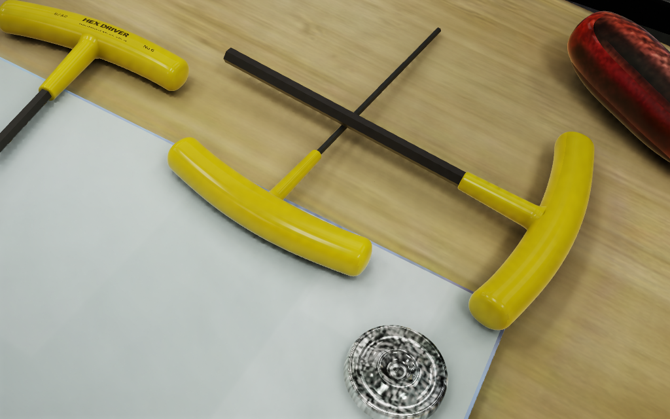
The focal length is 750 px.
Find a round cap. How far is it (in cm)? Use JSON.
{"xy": [375, 362], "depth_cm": 23.0}
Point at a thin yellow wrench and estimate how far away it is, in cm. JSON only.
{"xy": [277, 214], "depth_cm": 24.9}
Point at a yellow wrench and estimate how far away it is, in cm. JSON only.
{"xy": [36, 19], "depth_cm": 29.8}
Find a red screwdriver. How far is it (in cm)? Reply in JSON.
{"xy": [636, 99], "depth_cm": 30.7}
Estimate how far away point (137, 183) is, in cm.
26.5
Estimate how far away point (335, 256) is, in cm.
24.5
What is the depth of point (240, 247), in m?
0.255
